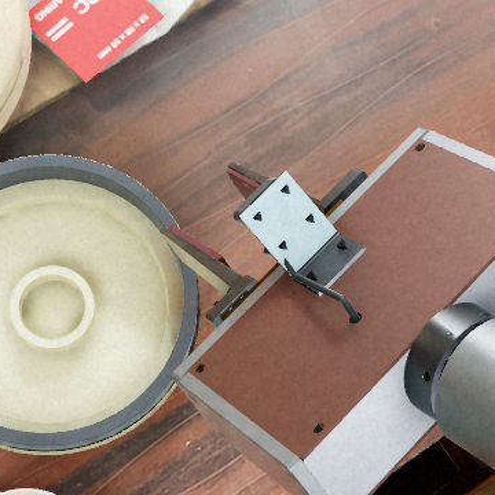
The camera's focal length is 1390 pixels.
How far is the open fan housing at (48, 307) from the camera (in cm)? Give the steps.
Real size ≈ 15.5 cm
Opposite edges: (48, 155), (48, 455)
Size in the image = 455 − 155 = 300 px
Depth = focal length × real size / size in the image = 1390 × 15.5 / 300 = 71.8 cm
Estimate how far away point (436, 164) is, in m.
0.574
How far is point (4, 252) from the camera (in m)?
0.749
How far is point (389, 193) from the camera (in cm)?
57.6
